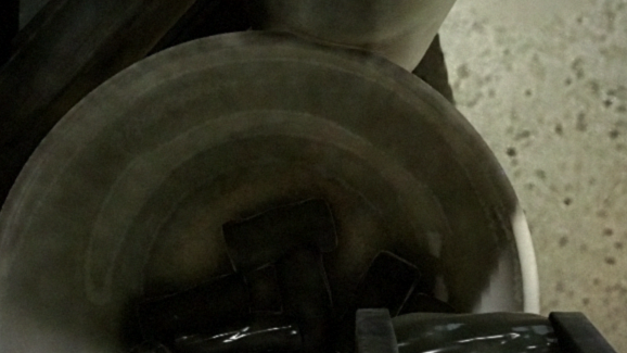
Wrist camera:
Input: Does the camera see the spot at (580, 297) from a shorter distance than the spot at (297, 39)?
Output: No
Input: In this picture, how far from the camera is the spot at (253, 335)?
Output: 27.0 cm or so.
Input: closest to cam between the spot at (229, 231) and the spot at (422, 129)?
Output: That's the spot at (422, 129).
Input: Can you tell how far the spot at (68, 148) is from the camera?
Output: Estimated at 22.7 cm.
Input: What is the depth value of the spot at (11, 150)?
Output: It's 24.4 cm away.
Input: Not the pixel distance, the real one: how far is the spot at (11, 150) from the spot at (580, 297)?
Output: Best guess: 21.4 cm.
